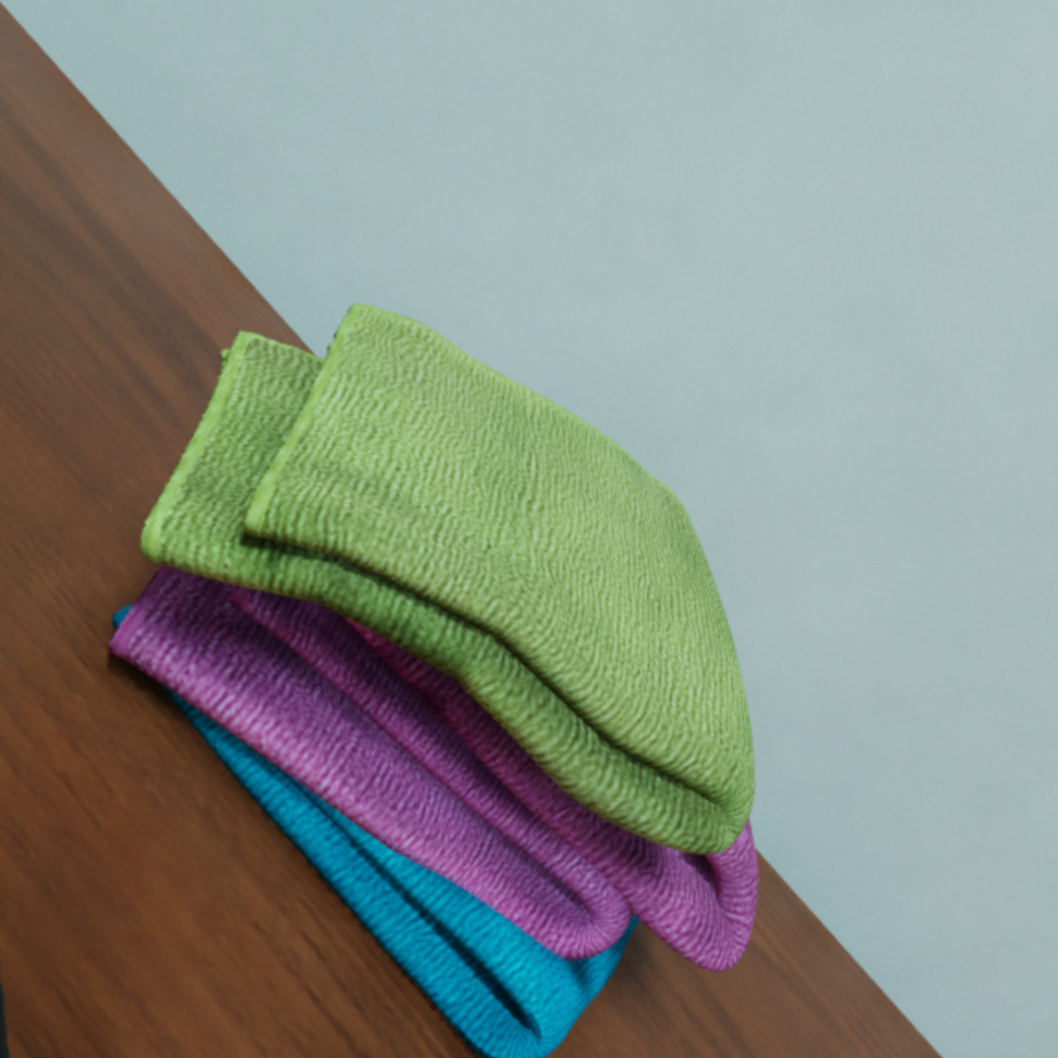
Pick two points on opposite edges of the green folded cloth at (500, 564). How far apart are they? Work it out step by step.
Actual span ≈ 15.2 cm
Opposite edges: (210, 399), (747, 704)
Span in pixels = sqrt((747 - 210)^2 + (704 - 399)^2) = 618 px
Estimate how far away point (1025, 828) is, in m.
0.488
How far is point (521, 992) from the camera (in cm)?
28.6
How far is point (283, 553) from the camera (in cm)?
24.2
